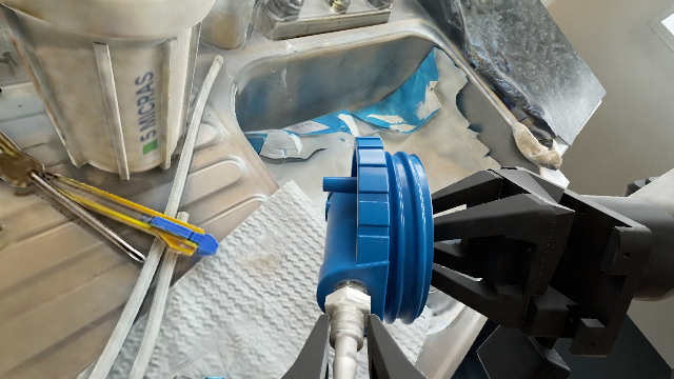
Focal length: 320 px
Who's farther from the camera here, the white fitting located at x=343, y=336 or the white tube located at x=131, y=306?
The white tube is more distant.
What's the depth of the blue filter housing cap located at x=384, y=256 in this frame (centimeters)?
It's roughly 12.5 cm from the lens.
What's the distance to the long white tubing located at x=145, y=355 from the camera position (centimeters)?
About 21.4 cm from the camera.
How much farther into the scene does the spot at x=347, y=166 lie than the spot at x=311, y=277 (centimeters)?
About 30.5 cm.
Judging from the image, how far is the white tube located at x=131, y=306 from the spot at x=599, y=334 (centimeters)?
That's roughly 26.8 cm.
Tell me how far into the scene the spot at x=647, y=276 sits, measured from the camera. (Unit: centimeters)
About 15.3 cm from the camera.
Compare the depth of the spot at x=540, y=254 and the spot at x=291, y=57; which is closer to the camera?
the spot at x=540, y=254
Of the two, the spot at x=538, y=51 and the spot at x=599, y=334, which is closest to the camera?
The spot at x=599, y=334 is closer to the camera.
